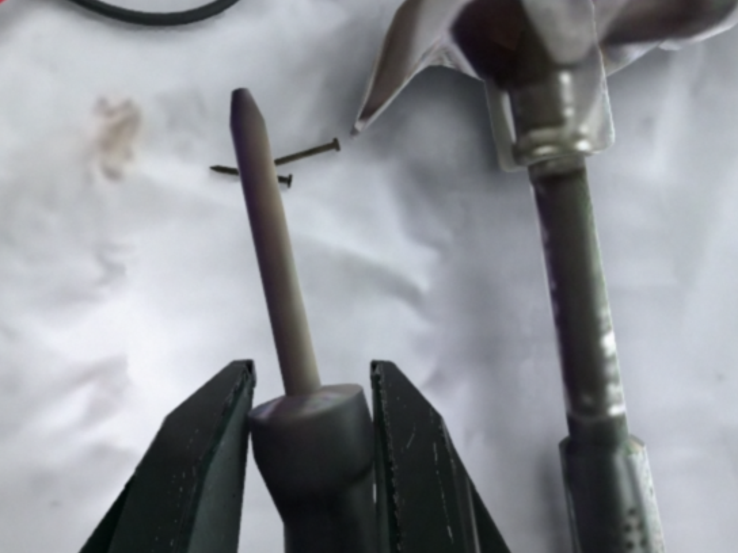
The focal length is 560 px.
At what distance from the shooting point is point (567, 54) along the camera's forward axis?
140 millimetres

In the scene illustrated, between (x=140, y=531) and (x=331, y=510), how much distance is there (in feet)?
0.100

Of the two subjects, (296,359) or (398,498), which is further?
(296,359)

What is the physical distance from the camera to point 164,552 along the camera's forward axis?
0.058 m

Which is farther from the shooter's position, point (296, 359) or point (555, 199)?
point (555, 199)

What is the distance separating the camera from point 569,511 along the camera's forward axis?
0.504 feet

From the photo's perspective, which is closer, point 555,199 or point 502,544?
point 502,544

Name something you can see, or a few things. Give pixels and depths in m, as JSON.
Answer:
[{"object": "black screwdriver", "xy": [334, 536], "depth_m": 0.083}]

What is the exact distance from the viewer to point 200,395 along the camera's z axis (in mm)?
83

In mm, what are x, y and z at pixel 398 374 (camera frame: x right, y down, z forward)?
(5, 16, 90)

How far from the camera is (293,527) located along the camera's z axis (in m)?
0.085

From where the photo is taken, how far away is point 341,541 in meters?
0.083

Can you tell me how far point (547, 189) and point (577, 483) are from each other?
7.7 centimetres

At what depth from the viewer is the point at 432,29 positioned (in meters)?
0.135

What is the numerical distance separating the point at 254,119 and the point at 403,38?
0.061 metres

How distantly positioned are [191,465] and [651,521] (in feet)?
0.419

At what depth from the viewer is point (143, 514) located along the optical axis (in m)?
0.061

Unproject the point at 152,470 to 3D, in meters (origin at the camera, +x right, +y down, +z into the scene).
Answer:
(-0.026, 0.023, 0.065)
